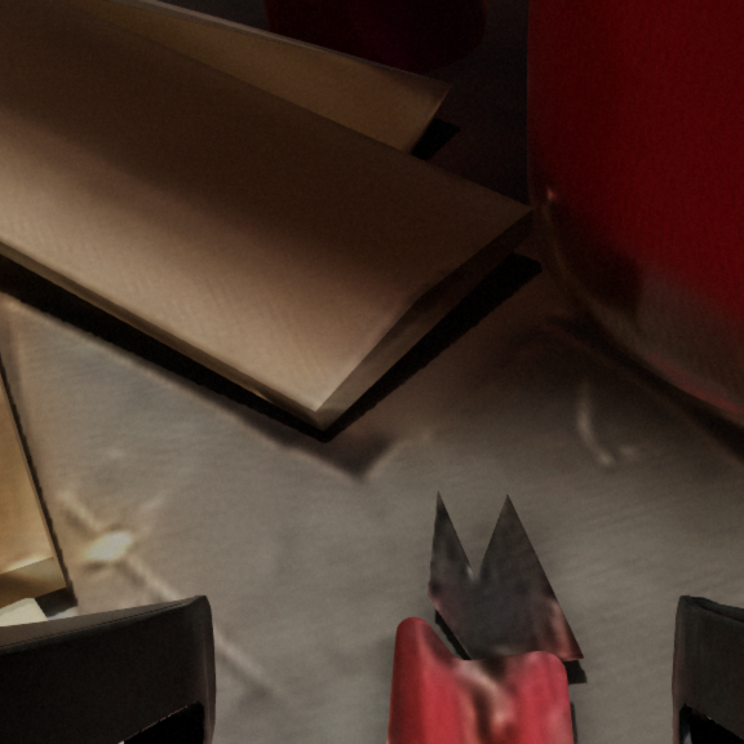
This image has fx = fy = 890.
Q: Which is nearer the fingertip pads, the red snips or the wooden stave at (268, 203)?
A: The red snips sits closer.
Q: Teleop check — nudging the hand 90 millimeters forward, would it still be short of the spot at pixel (567, 660)?
A: no
Q: The gripper tips — how far from the spot at pixel (410, 74), in mm?
A: Looks like 212 millimeters.
Q: What about the spot at pixel (674, 215), within 200 millimeters of the jaw tips?
A: yes
Q: Does the spot at pixel (567, 660) appear on the left or right relative to the tool tip?
A: The spot at pixel (567, 660)? right.
